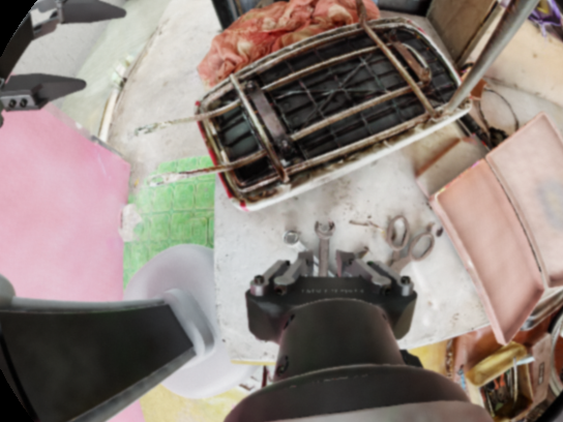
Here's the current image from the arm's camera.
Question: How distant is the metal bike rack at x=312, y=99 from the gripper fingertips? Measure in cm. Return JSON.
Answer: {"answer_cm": 16.3}

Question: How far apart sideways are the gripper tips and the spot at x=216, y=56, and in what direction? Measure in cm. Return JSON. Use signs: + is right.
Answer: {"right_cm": -15.9}

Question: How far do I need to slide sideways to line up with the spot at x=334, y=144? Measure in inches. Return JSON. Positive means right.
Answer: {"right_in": 0.5}

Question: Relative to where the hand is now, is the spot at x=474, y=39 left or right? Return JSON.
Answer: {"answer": "right"}

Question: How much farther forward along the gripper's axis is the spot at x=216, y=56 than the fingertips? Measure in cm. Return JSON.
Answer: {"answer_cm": 9.6}

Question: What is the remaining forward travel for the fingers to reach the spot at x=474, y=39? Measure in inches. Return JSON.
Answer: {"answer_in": 2.8}

